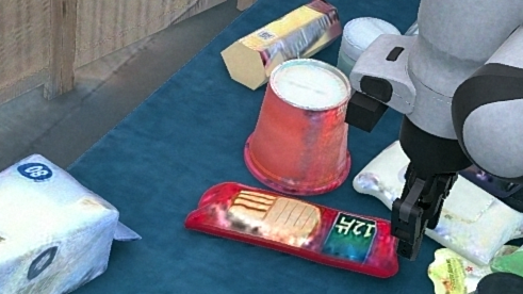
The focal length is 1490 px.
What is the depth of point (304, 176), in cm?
163.7
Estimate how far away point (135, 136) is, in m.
1.677
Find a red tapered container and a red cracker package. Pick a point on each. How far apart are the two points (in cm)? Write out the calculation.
Red tapered container: pixel (292, 135), depth ≈ 160.6 cm
Red cracker package: pixel (230, 216), depth ≈ 156.0 cm
Gap in the image plane ≈ 10.9 cm
Depth gap = 160.6 - 156.0 = 4.6 cm
Distance = sqrt(gap in the image plane^2 + depth gap^2) = sqrt(10.9^2 + 4.6^2) = 11.8 cm
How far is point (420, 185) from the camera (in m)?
1.319
